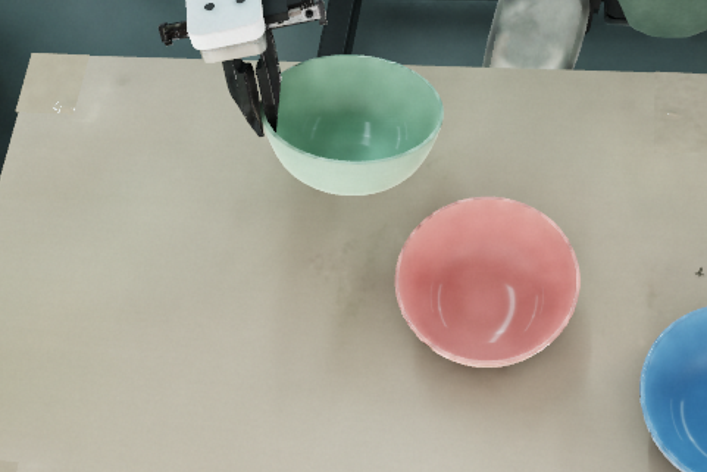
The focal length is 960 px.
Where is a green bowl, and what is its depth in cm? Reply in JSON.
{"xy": [337, 131], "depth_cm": 76.0}
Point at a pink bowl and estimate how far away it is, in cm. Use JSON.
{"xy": [491, 274], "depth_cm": 75.9}
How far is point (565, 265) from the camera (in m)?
0.716
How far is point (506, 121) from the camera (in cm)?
81.5
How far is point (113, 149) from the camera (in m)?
0.854
